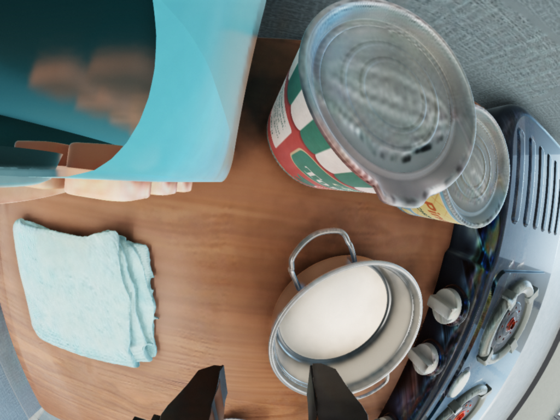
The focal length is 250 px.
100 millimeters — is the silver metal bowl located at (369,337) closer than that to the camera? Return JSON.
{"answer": false}

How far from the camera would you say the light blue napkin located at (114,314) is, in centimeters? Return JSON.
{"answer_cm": 12.6}

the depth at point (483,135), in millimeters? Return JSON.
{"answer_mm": 105}

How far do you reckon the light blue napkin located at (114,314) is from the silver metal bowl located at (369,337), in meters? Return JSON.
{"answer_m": 0.180}

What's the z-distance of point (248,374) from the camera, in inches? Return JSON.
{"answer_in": 6.1}

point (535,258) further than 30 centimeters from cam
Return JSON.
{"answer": false}

